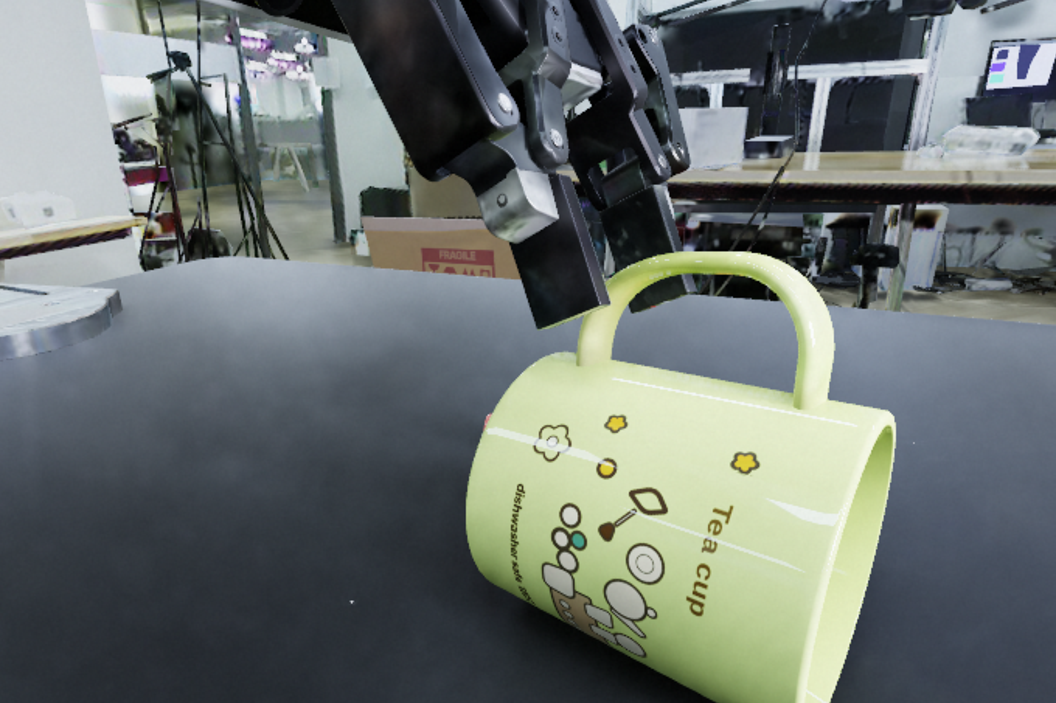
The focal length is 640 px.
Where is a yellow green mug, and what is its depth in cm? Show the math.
Location: (693, 502)
Opposite edges: (613, 648), (809, 281)
Span in the image = √((809 − 613)² + (648 − 281)²) = 416 px
Real span ≈ 10.5 cm
Depth = focal length × real span ÷ span in the image = 640 × 10.5 ÷ 416 = 16.2 cm
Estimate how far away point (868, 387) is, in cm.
38.5
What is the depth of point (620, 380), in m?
0.185
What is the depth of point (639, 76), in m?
0.203
